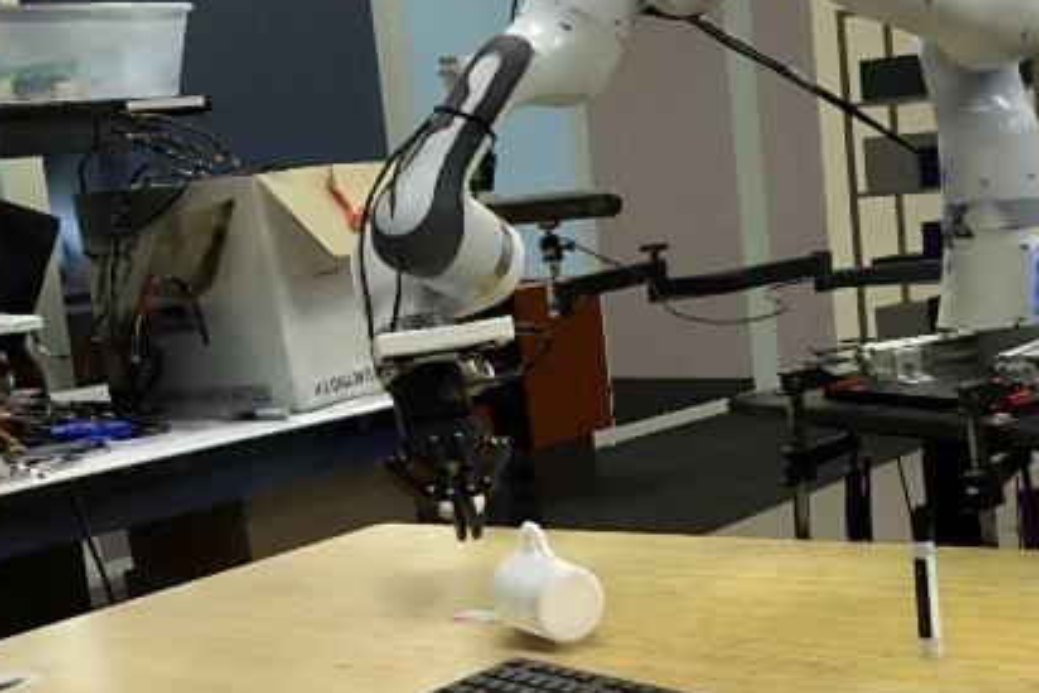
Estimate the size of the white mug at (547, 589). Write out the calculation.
Real span: about 10.3 cm
Edges: (501, 562), (598, 619)
Apparent span = sqrt((598 - 501)^2 + (619 - 562)^2) = 113 px
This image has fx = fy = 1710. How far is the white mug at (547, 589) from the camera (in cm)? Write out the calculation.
Depth = focal length * real span / apparent span = 1710 * 10.3 / 113 = 155.9 cm
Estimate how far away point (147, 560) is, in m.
2.375
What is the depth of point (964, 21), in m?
1.760
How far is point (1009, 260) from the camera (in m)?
1.848
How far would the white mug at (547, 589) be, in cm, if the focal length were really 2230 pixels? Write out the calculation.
Depth = focal length * real span / apparent span = 2230 * 10.3 / 113 = 203.3 cm
